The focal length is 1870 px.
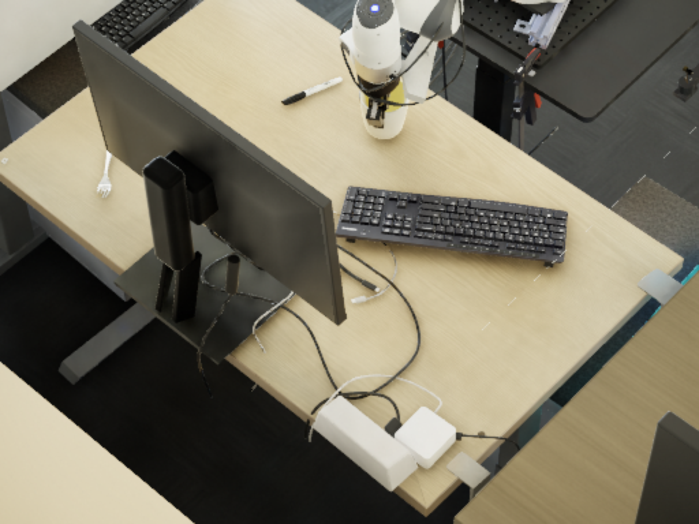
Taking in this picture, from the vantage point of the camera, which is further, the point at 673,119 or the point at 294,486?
the point at 673,119

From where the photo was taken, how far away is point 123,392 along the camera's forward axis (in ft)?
14.025

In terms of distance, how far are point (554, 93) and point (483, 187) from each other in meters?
0.310

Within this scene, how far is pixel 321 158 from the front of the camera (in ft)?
12.205

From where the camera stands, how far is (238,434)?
13.791 ft

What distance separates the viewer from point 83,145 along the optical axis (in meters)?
3.747

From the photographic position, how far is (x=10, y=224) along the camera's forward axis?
173.27 inches

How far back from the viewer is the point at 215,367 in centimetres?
431.3

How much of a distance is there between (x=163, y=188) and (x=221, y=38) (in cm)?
82.5

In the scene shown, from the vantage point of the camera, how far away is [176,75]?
3.859 m

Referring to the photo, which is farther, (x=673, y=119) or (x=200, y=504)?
(x=673, y=119)

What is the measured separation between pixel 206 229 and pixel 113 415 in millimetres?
798

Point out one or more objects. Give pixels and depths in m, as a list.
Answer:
- small white power adapter [429, 445]: 3.277 m
- black keyboard [512, 232]: 3.563 m
- black monitor [202, 167]: 3.222 m
- white charging station [362, 448]: 3.244 m

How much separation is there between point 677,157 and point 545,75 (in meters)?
0.914

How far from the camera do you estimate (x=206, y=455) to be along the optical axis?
417.2 centimetres

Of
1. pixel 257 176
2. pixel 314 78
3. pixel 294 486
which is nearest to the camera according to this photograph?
pixel 257 176

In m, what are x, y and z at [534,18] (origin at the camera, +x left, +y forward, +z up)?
(-0.386, 3.909, 0.508)

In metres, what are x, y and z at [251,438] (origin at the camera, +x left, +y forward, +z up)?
(0.219, 4.197, -0.396)
